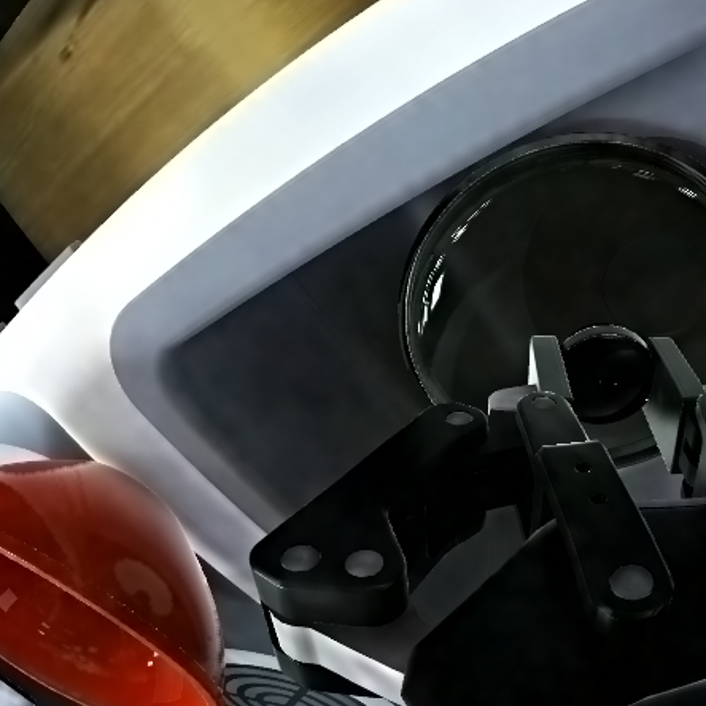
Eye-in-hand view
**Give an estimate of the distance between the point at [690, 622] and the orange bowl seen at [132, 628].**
They're about 4.4 inches apart.

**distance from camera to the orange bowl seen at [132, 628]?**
Looks like 4.8 inches.

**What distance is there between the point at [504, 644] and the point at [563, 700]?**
About 0.4 inches, straight-line.

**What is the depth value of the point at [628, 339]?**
That's 5.7 inches.

